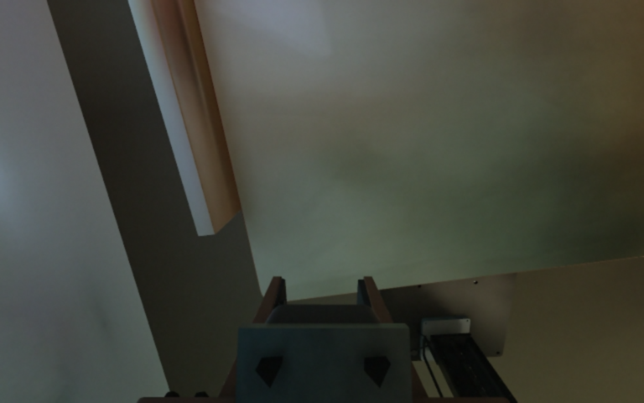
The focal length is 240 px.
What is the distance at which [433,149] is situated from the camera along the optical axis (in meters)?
0.369

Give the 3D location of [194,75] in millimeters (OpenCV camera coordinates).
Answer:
(-180, -177, 336)

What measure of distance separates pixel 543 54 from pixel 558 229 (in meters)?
0.279

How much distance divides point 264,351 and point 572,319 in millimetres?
2035

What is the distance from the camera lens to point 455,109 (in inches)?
13.87

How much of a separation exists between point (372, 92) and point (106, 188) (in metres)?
1.378

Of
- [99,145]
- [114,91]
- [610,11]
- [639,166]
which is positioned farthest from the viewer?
[99,145]

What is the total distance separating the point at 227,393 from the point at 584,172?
1.800ft

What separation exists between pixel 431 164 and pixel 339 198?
15.5 centimetres

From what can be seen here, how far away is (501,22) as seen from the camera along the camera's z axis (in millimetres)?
320

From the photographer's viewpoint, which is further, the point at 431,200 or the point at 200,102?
the point at 431,200

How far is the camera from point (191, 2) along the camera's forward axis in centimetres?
35.3

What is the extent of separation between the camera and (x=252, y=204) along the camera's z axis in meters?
0.398

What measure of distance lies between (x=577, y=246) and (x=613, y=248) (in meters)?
0.063

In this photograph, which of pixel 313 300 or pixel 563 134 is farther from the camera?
pixel 313 300

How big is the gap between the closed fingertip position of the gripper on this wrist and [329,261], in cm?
30.9

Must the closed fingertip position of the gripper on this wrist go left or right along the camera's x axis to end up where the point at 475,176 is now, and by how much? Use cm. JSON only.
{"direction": "right", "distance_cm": 24.6}

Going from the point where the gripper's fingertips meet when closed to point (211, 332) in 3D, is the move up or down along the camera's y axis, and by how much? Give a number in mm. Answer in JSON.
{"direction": "down", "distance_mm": 713}

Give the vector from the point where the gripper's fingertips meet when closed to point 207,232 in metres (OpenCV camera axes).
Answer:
(-0.165, -0.006, 0.219)

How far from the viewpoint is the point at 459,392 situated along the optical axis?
0.666m

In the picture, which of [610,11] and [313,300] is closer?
[610,11]

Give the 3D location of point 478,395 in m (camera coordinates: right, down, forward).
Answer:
(0.450, 0.559, 0.686)

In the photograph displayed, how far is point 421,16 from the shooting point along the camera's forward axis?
0.319 meters

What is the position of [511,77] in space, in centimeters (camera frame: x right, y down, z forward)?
(26.9, -17.6, 33.9)

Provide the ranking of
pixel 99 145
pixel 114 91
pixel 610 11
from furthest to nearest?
pixel 99 145, pixel 114 91, pixel 610 11

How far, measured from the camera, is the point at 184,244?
123.4 cm

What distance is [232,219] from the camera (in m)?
1.191
